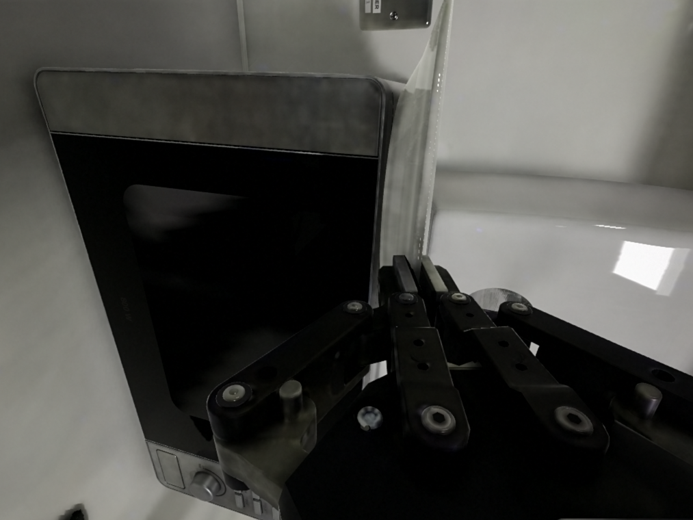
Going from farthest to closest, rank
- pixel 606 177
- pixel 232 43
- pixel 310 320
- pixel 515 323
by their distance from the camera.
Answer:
pixel 232 43
pixel 606 177
pixel 310 320
pixel 515 323

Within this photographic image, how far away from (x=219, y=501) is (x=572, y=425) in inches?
17.75

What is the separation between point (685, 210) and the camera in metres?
0.372

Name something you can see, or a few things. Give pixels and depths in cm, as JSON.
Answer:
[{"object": "white plate", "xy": [410, 166], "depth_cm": 15.7}]

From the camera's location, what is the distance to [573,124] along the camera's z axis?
1.388ft

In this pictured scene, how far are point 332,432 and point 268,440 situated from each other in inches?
0.62

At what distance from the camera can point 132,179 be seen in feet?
0.812

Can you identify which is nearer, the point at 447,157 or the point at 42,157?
the point at 42,157

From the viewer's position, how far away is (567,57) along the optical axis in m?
0.399

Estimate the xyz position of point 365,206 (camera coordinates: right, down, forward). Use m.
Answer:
(0.011, -0.031, 0.209)

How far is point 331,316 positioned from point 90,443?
0.368m

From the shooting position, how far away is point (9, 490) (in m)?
0.274

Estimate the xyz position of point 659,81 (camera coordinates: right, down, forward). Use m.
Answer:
(0.340, -0.194, 0.386)

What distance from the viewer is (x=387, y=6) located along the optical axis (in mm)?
417

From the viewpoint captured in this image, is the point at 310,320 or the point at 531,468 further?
the point at 310,320

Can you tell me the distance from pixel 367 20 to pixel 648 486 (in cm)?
49.2

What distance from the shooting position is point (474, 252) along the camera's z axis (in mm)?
385

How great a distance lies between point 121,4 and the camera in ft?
1.009
